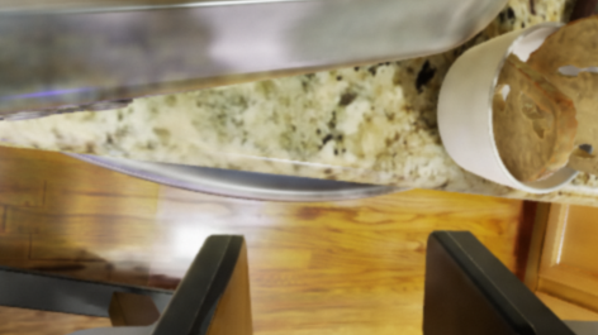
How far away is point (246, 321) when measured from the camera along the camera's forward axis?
80 mm

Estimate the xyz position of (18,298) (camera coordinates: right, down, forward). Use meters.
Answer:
(-0.546, 0.257, 0.974)

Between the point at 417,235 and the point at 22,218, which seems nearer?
the point at 22,218

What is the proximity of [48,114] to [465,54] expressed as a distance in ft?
0.869

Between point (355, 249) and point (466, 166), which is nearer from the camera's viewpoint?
point (466, 166)

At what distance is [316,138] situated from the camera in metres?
0.309

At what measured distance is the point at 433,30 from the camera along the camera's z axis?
104 millimetres

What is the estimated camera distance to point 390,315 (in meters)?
1.514

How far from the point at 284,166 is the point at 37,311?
1.010 metres

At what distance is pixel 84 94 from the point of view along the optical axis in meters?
0.080

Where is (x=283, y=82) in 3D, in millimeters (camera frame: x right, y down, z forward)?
(-9, -49, 296)

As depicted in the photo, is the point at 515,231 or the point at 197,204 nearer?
the point at 197,204

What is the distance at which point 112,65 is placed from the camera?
7.8cm

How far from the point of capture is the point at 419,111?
34.2 centimetres

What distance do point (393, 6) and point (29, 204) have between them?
113.2 centimetres

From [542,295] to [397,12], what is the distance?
5.687 feet

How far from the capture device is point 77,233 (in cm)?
110.5
